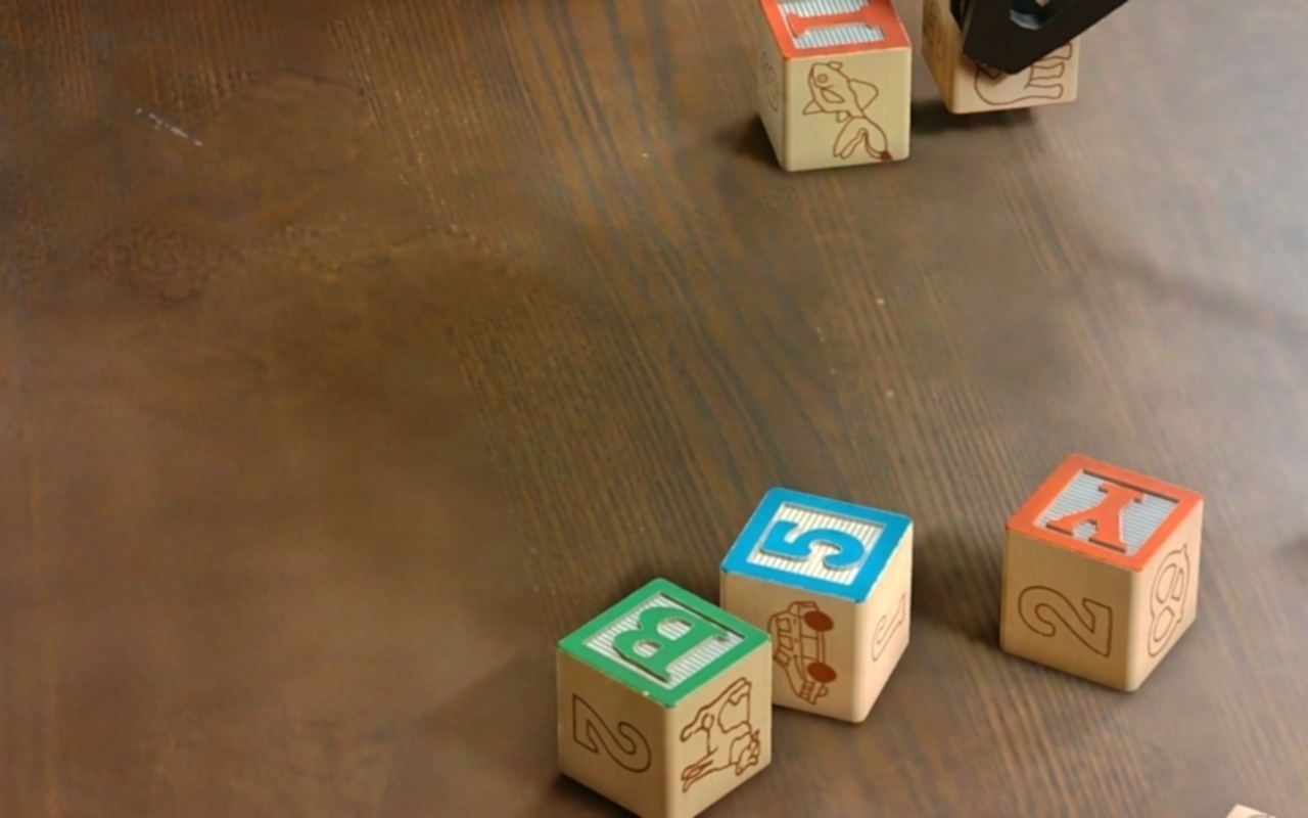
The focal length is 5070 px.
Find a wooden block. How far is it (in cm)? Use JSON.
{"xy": [841, 648], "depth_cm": 97.1}
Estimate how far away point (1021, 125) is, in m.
1.16
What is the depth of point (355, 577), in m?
1.02
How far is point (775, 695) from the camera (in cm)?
98.3
